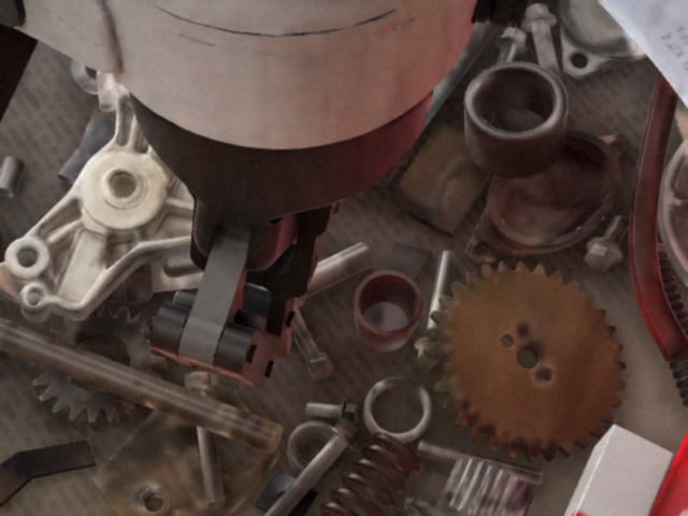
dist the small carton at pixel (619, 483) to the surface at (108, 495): 0.166 meters
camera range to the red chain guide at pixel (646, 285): 0.504 meters
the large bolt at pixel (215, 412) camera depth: 0.478 meters
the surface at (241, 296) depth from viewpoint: 0.377 meters
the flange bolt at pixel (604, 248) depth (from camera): 0.517 meters
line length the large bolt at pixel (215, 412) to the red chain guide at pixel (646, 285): 0.153 meters
